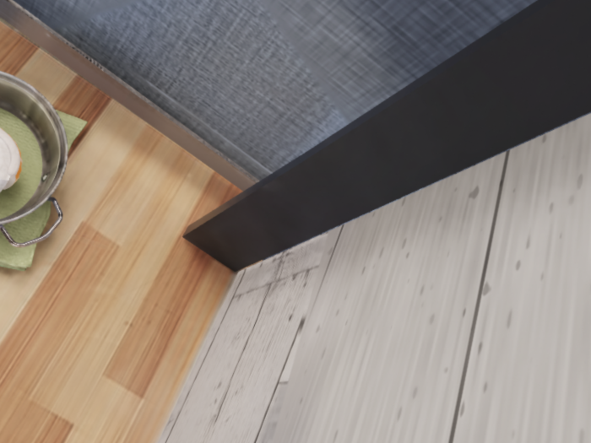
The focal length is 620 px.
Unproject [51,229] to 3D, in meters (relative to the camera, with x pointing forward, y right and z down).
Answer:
(0.345, -0.140, 0.004)

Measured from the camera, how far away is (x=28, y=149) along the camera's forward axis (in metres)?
0.376

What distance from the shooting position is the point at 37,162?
37.8 cm

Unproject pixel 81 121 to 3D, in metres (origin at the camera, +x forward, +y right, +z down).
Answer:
(0.401, -0.144, -0.067)

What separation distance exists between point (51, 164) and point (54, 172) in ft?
0.051

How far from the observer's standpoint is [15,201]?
1.195ft

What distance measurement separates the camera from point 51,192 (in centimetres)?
34.9

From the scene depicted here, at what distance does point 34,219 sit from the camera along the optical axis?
0.368 metres

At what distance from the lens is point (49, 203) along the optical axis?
37.5 centimetres

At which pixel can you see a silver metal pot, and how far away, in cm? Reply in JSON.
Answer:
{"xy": [30, 102], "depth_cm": 36.6}

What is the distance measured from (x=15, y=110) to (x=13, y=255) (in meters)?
0.094

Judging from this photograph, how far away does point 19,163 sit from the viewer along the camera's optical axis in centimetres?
34.4

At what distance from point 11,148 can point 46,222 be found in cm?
5.3

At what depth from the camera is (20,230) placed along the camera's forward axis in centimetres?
36.2
